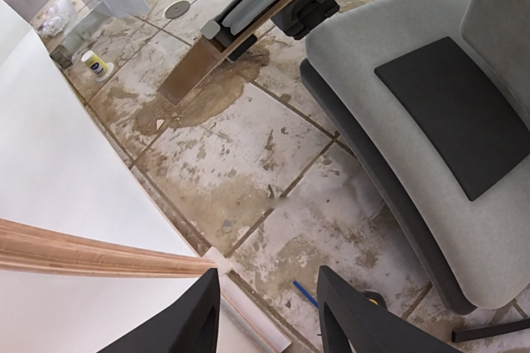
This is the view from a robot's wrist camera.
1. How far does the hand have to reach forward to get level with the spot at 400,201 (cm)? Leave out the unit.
24.5
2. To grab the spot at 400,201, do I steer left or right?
right
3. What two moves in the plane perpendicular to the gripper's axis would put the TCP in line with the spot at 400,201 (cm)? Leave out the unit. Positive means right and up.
(19.0, -9.1)
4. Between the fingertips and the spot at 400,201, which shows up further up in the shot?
the spot at 400,201
